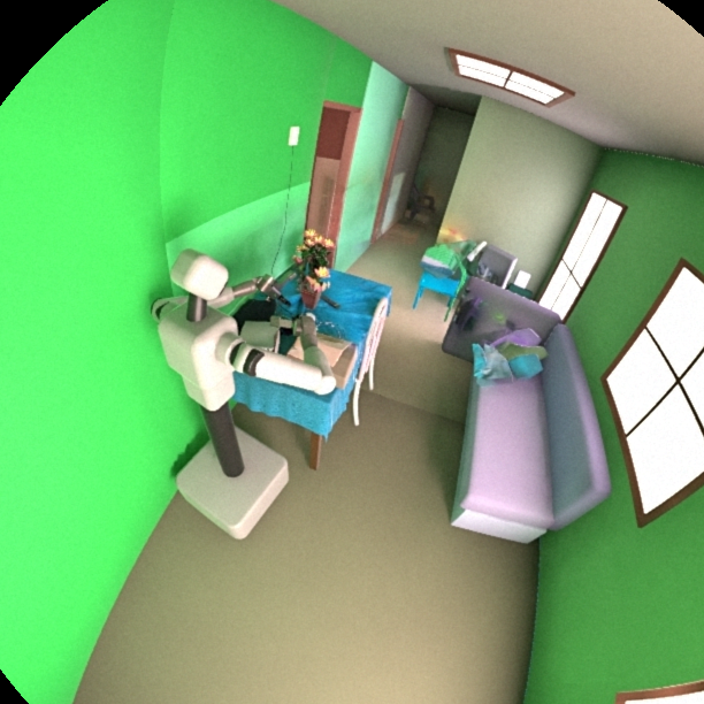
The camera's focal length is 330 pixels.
Can you estimate how far point (436, 571) is from the flower planter at (314, 285)? Answer: Just about 1.78 m.
What depth would a depth sensor at the camera report for the flower planter at (314, 285)? Answer: That's 1.79 m.
Report the depth value at point (334, 580). Answer: Looks like 1.46 m.
So is point (436, 571) further from the camera than 1 m, would you say? Reply YES or NO. Answer: YES.
Judging from the image, how far is point (582, 446) from point (334, 580)? Answer: 1.59 m or so.
Which of the two, point (365, 491) or point (312, 691), is further from the camera? Answer: My answer is point (365, 491).
Work out which of point (582, 446) and point (603, 498) is closer to the camera. Answer: The nearer one is point (603, 498).
